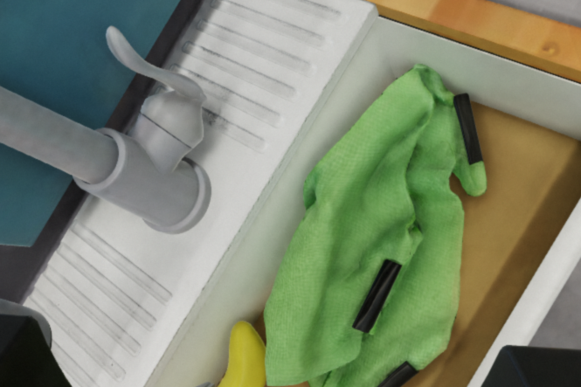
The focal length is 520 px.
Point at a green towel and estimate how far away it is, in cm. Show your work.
Position in the image: (368, 321)
Edges: (301, 220), (459, 270)
Size in the image = sqrt((459 - 301)^2 + (270 - 220)^2) = 166 px
Physical size: about 10.6 cm
Distance from the camera = focal length * physical size / size in the image = 520 * 10.6 / 166 = 33.2 cm
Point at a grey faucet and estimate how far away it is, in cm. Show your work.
Position in the image: (2, 115)
Edges: (8, 146), (30, 100)
Size in the image = sqrt((30 - 8)^2 + (146 - 100)^2) = 51 px
Physical size: about 2.1 cm
Distance from the camera = focal length * physical size / size in the image = 520 * 2.1 / 51 = 21.4 cm
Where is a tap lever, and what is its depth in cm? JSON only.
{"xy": [171, 105], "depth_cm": 27.7}
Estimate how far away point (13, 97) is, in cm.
20.9
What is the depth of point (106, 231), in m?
0.350
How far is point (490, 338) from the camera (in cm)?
31.8
